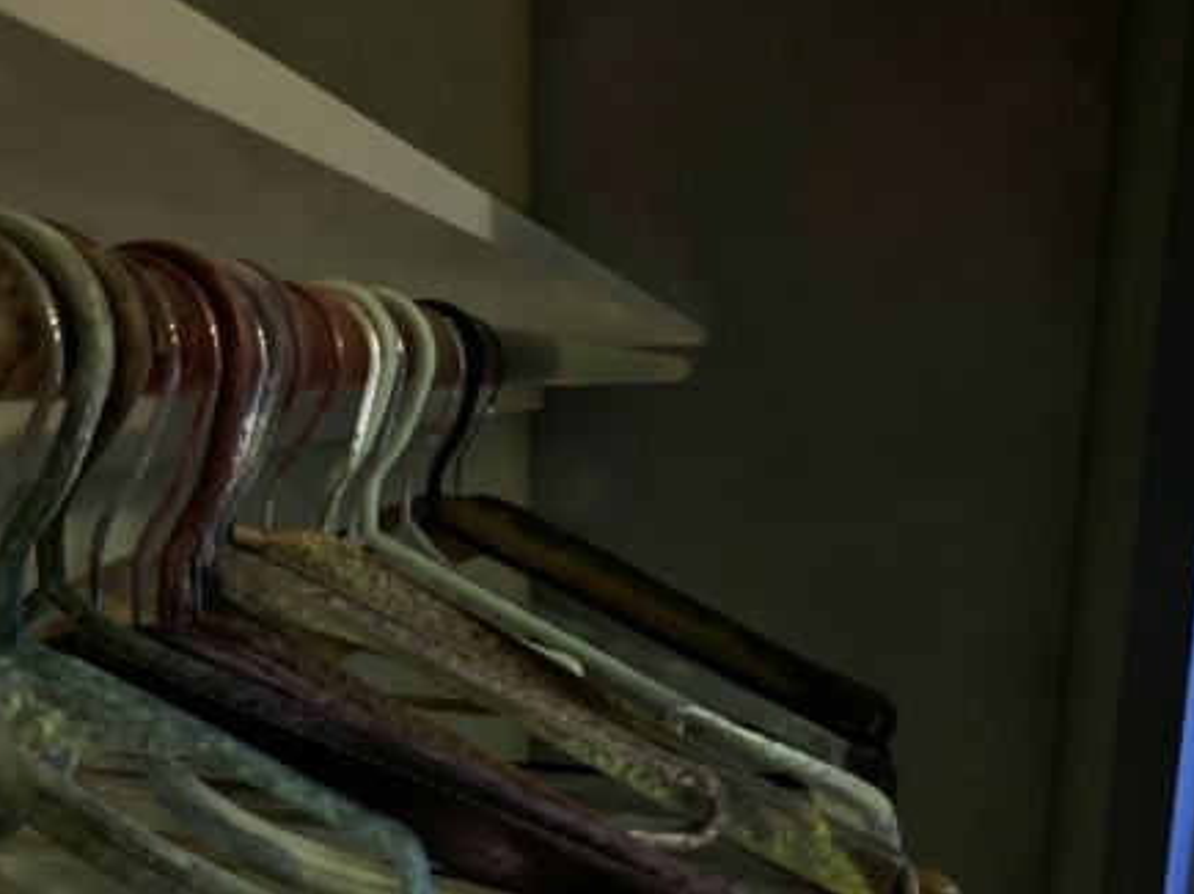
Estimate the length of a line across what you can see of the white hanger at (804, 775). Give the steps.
Real span ≈ 8.4 cm
Endpoints: (674, 708), (896, 823)
Span in the image = √((896 - 674)² + (823 - 708)²) = 250 px
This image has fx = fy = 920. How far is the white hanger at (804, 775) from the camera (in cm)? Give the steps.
Distance = focal length · real span / span in the image = 920 · 8.4 / 250 = 30.9 cm
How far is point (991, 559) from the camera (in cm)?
127.0
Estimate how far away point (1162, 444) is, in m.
1.00
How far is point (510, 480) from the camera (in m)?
1.35
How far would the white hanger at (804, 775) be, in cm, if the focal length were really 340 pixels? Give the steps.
Distance = focal length · real span / span in the image = 340 · 8.4 / 250 = 11.4 cm
